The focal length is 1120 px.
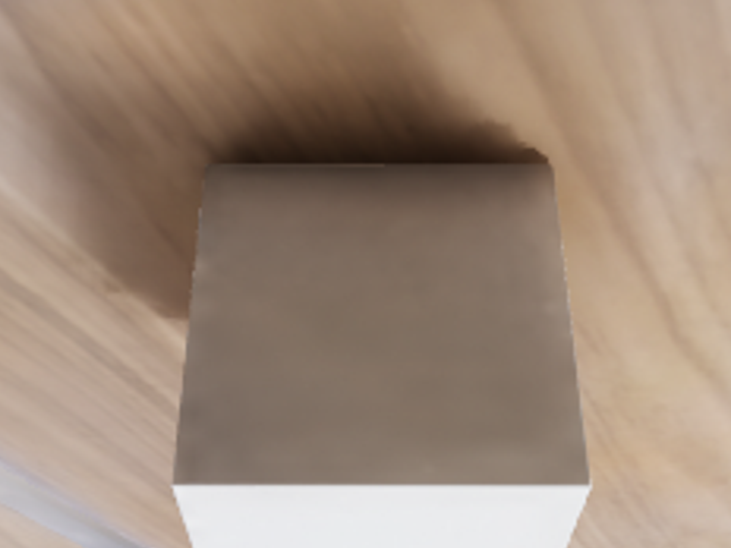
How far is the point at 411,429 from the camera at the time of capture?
0.175m

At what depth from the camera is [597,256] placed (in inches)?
9.13

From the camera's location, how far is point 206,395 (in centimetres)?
17.9

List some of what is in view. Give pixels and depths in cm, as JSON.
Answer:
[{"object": "white block", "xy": [433, 348], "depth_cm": 18.4}]

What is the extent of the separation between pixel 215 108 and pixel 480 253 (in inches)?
2.07

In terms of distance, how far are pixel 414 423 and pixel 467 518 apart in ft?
0.060

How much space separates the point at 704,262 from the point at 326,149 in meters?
0.085

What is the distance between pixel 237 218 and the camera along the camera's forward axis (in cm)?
19.9

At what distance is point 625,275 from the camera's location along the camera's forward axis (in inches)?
9.35

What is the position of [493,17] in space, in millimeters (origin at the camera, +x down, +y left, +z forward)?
(-41, -20, 179)

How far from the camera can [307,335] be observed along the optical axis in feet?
0.608

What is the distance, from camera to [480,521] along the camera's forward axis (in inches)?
7.12

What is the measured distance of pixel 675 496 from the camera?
0.331 m

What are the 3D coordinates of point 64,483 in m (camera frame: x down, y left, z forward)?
(0.061, 0.088, 0.325)

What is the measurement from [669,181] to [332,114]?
0.065m
